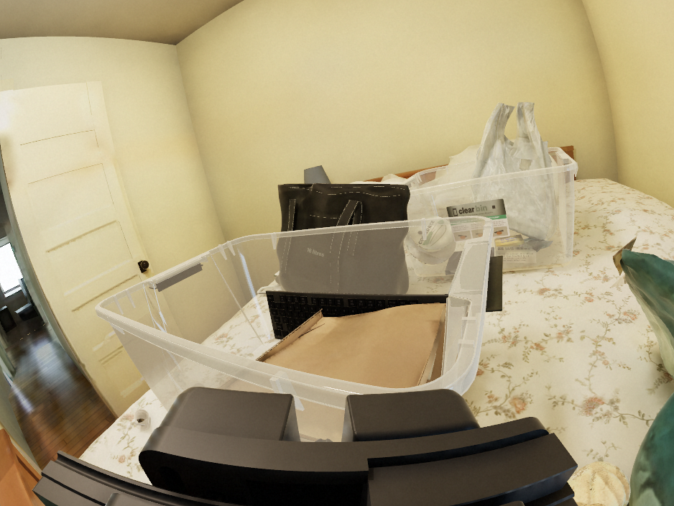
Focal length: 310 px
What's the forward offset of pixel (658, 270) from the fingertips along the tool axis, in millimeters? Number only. 47
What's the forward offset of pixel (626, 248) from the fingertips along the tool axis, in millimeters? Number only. 117
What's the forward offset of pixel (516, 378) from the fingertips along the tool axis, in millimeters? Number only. 240
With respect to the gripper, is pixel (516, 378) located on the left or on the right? right
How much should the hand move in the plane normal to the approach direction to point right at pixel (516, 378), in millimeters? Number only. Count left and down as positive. (-310, 171)
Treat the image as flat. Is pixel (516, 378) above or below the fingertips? above
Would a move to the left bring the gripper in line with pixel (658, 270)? no
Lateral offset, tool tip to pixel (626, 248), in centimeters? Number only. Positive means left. -33.6
